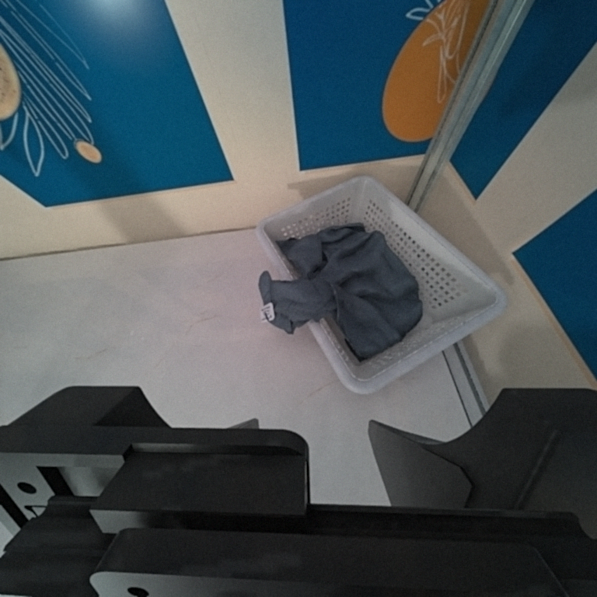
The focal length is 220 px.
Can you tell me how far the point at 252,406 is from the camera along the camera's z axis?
360 millimetres

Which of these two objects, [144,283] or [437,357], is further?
[144,283]

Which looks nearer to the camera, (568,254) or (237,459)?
(237,459)

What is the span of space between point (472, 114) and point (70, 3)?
535 millimetres

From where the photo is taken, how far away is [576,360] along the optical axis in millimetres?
240

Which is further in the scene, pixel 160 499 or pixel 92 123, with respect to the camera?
pixel 92 123

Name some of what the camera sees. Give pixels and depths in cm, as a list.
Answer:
- white plastic basket [460,320]: 29.6 cm

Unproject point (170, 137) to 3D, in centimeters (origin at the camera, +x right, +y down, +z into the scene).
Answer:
(-21.4, -26.8, 36.1)

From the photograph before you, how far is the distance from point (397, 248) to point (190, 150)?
41.3 centimetres

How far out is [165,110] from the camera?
32.8 centimetres

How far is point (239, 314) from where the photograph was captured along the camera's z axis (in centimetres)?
43.8

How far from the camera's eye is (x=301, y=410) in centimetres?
35.1

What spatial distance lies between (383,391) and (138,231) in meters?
0.65

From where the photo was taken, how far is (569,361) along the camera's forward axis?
247mm

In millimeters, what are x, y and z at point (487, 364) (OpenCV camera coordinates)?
(317, 112, 363)

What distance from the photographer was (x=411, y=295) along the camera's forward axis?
0.40 metres

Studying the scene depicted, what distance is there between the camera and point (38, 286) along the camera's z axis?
522 mm

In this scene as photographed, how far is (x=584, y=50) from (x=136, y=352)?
0.72 meters
